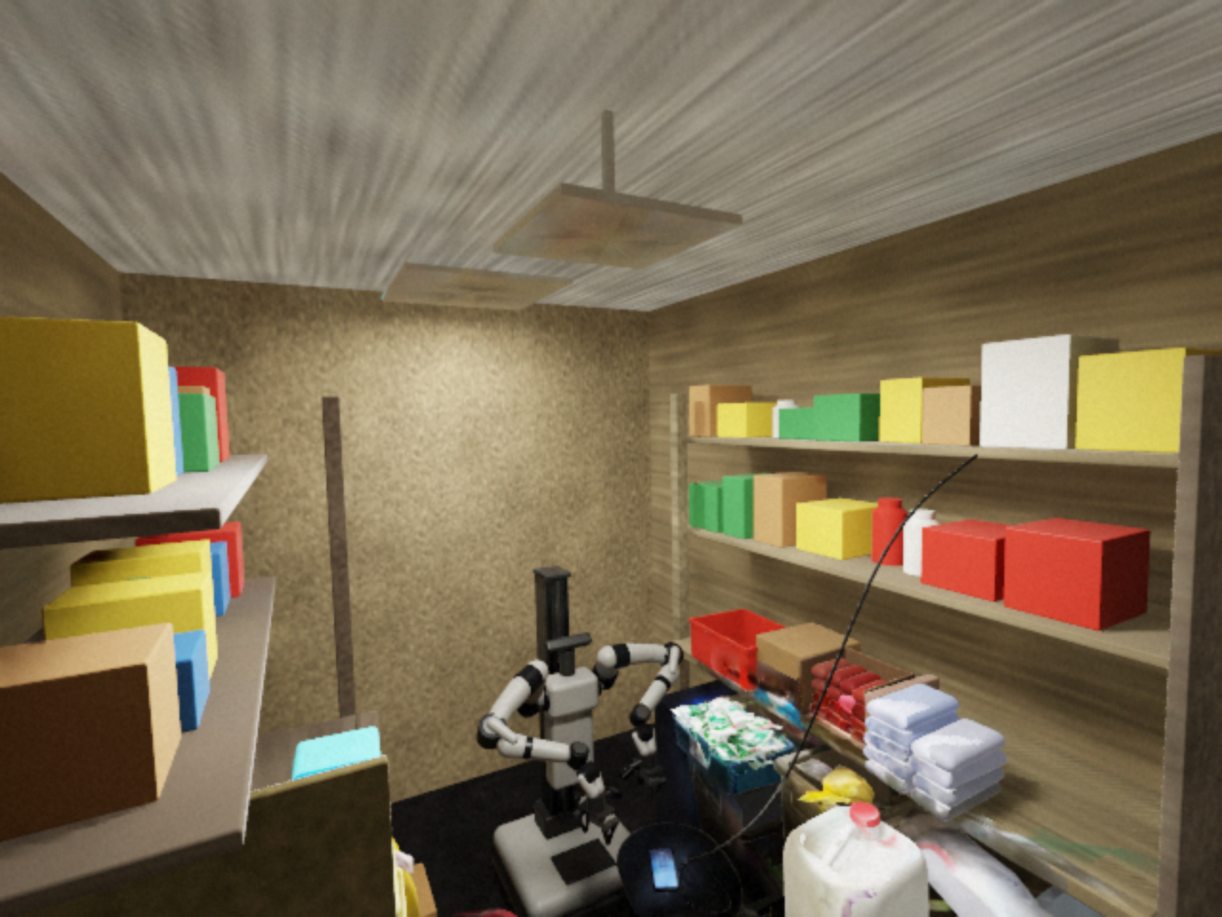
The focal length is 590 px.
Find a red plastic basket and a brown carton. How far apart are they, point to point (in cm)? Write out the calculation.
Red plastic basket: at (716, 648), depth: about 211.0 cm
Brown carton: at (785, 650), depth: about 185.4 cm
Gap across the image: about 18.5 cm
Depth gap = 211.0 - 185.4 = 25.6 cm
Distance = sqrt(gap across the image^2 + depth gap^2) = sqrt(18.5^2 + 25.6^2) = 31.6 cm
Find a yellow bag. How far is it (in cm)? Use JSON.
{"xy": [848, 786], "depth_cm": 159.9}
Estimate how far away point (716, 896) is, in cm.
175.9
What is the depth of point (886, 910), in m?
1.240
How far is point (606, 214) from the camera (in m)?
1.010
